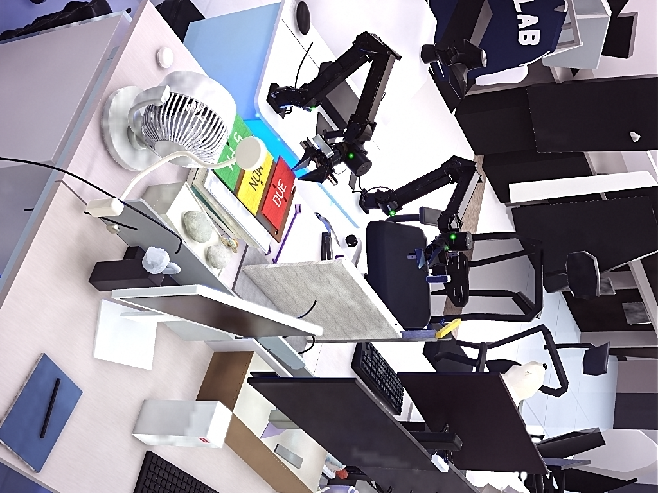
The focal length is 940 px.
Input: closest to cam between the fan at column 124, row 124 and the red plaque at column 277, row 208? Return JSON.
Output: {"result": "fan"}
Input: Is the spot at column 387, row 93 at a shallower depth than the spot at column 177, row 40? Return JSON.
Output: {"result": false}
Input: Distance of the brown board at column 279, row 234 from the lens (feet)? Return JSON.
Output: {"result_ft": 8.7}
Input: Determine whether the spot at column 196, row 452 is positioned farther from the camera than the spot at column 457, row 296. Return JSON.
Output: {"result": false}
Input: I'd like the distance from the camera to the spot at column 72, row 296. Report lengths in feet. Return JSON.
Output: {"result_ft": 6.9}
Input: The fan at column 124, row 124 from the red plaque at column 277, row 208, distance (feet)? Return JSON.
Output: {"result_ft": 1.8}
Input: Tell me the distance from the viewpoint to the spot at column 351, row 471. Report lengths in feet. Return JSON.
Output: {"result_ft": 9.7}
